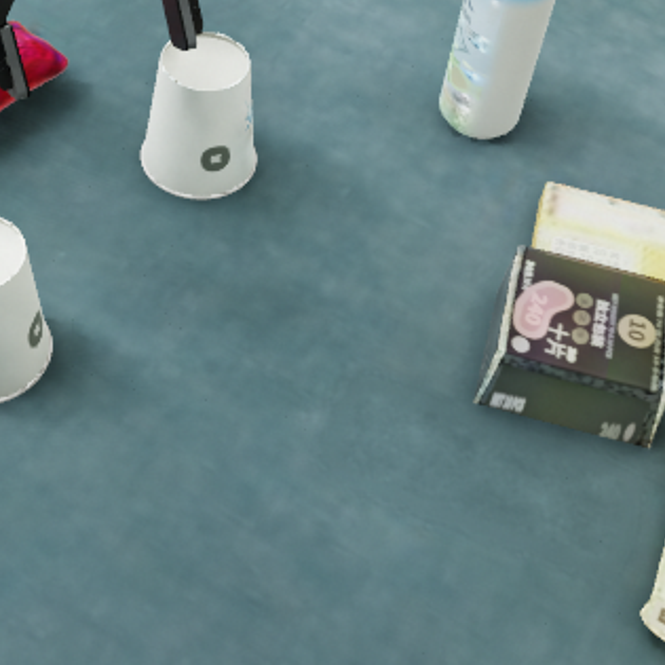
sensor-to-black snack box at column 552, row 328 distance: 70.0 centimetres.
point column 421, row 307 distance to camera: 75.9 centimetres.
distance from camera to point column 155, row 115: 76.3 centimetres.
point column 39, row 68 z distance from camera: 79.4 centimetres.
deeper of point column 444, row 150 and point column 566, row 486: Point column 444, row 150.
distance camera to point column 575, row 465: 70.6 centimetres.
point column 243, row 275 camera distance: 75.7 centimetres.
measured distance point column 243, row 275 to the black snack box at column 552, row 328: 18.1 centimetres.
